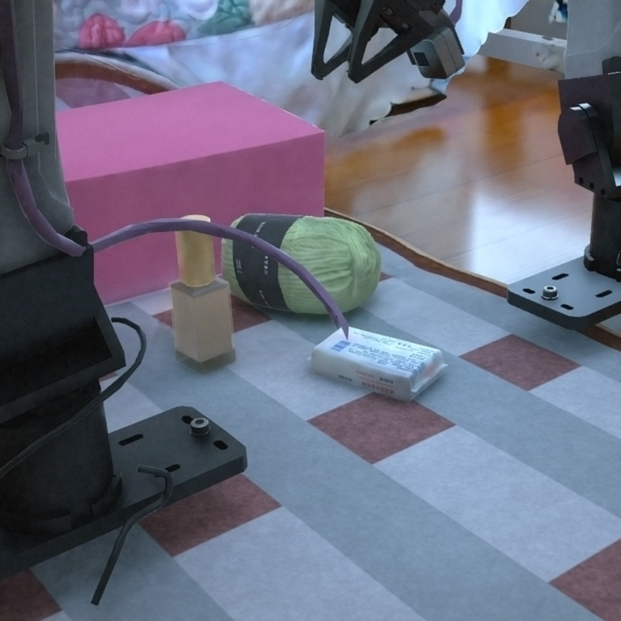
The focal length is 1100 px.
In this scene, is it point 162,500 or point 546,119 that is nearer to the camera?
point 162,500

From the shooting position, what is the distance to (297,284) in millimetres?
813

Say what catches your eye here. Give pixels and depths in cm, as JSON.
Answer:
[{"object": "beige foundation bottle", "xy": [206, 320], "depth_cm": 75.4}, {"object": "white tissue pack", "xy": [382, 358], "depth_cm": 73.2}]

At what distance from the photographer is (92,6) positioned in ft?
3.423

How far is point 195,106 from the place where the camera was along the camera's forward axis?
99.8 centimetres

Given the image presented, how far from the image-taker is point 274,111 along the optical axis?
97.2 centimetres

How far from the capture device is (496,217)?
3.407 ft

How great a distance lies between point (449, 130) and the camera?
51.28 inches

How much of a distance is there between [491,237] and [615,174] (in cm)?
22.6

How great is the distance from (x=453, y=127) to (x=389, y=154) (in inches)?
4.91

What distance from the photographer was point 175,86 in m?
1.098

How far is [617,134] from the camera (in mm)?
746

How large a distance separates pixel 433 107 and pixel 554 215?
409 millimetres

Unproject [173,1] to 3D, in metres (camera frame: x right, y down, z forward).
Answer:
(-0.133, -0.301, 1.069)

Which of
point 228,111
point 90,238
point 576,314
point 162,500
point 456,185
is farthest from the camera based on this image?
point 456,185

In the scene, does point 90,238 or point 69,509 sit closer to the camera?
point 69,509

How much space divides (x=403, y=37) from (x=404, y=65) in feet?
1.200

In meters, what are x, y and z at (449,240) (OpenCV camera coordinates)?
(0.125, -0.063, 0.991)
